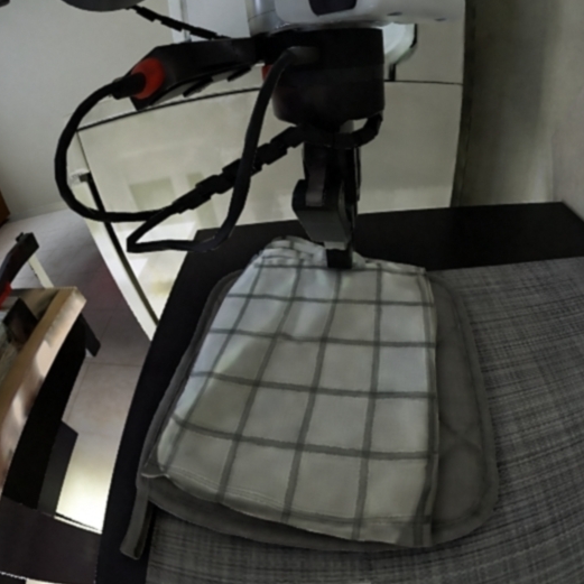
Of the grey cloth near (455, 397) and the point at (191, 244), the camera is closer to the point at (191, 244).
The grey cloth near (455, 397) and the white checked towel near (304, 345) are 10 centimetres apart.
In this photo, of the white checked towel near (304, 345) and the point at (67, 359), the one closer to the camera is the white checked towel near (304, 345).
